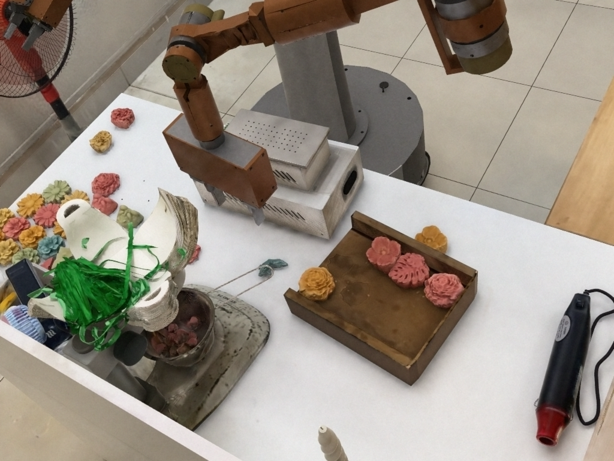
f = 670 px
Quick check: how far is the pink peony located at (437, 287) from the pink daisy located at (50, 212)?
Options: 76.2 cm | 150.3 cm
Answer: 76.2 cm
Tell me how far into the scene the orange peony located at (316, 283) sits, measured from the camera.
Options: 171.5 cm | 102.8 cm
Answer: 102.8 cm
Is distance camera to the black heat gun located at (570, 371) smaller than 70 cm?
Options: No | Yes
Answer: No
Length of the straight line joining the black heat gun located at (570, 371) and the orange peony located at (316, 283)?
Options: 37.7 cm | 22.8 cm
Answer: 37.7 cm
Need the farther of the pink peony located at (437, 287) and the pink daisy located at (50, 212) from the camera.
Options: the pink peony | the pink daisy
Answer: the pink daisy
Tell me how far into the scene the surface at (501, 259) sits, measured from the camera.
Options: 177.6 cm | 105.9 cm | 498.7 cm | 297.6 cm
Answer: 105.9 cm
Say the depth of the surface at (479, 138).
Options: 124.0 cm | 68.0 cm | 226.1 cm
Answer: 226.1 cm
What is the distance between the surface at (501, 259) and the surface at (479, 138), measured point to point?
Options: 76.0 cm | 128.3 cm | 216.4 cm
Answer: 128.3 cm
